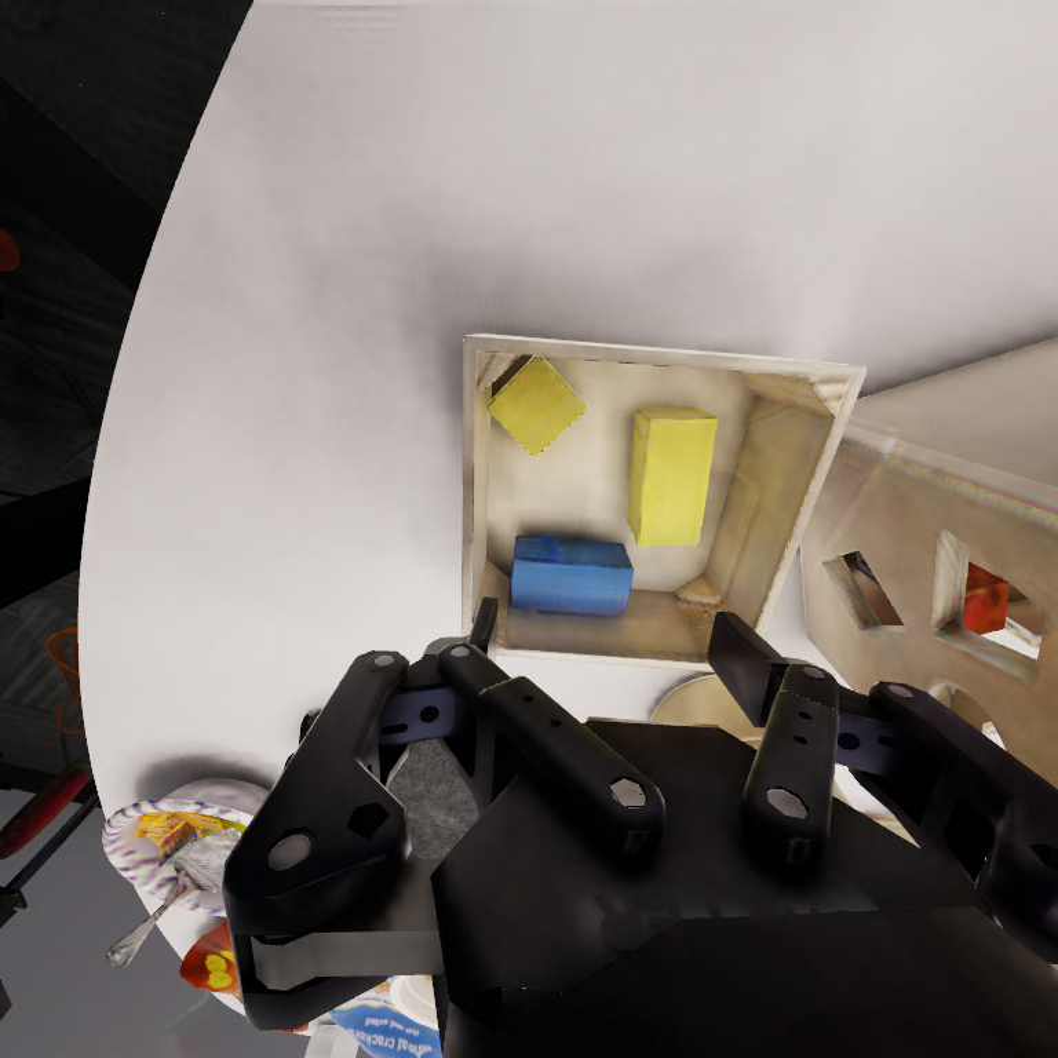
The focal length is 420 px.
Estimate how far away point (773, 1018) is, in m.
0.029
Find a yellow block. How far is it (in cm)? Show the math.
Pixel: (659, 467)
Opposite edges: (666, 545), (677, 406)
Span in pixels = √((677 − 666)² + (545 − 406)²) = 139 px
Actual span ≈ 6.3 cm
Distance from the camera = focal length × actual span / span in pixels = 420 × 6.3 / 139 = 19.0 cm
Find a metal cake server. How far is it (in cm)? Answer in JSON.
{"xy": [210, 849], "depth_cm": 30.7}
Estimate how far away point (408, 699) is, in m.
0.103
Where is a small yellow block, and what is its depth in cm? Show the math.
Pixel: (554, 401)
Opposite edges: (509, 433), (563, 379)
Span in pixels = √((563 − 509)² + (433 − 379)²) = 76 px
Actual span ≈ 3.0 cm
Distance from the camera = focal length × actual span / span in pixels = 420 × 3.0 / 76 = 16.6 cm
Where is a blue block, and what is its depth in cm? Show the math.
Pixel: (609, 568)
Opposite edges: (512, 571), (632, 580)
Span in pixels = √((632 − 512)² + (580 − 571)²) = 120 px
Actual span ≈ 5.9 cm
Distance from the camera = focal length × actual span / span in pixels = 420 × 5.9 / 120 = 20.6 cm
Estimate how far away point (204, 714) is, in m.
0.300
